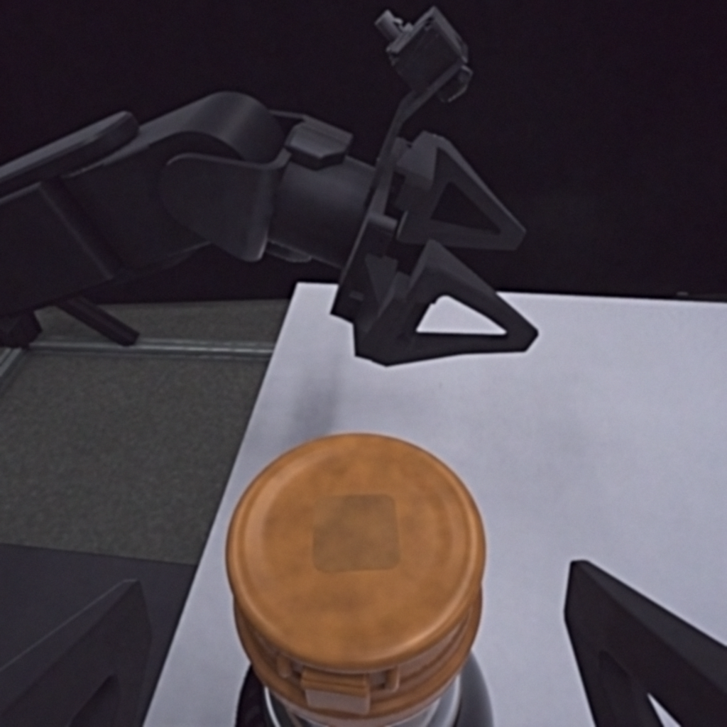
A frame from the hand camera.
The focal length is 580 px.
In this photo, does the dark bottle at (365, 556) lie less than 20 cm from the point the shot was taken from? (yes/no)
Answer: Yes.
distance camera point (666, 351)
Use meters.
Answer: About 0.472 m.
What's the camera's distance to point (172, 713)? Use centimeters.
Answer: About 28.1 cm.
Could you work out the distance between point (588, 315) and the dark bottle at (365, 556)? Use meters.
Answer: About 0.474 m.
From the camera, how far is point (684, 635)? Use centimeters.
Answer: About 7.5 cm.
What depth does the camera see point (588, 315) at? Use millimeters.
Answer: About 510 mm.
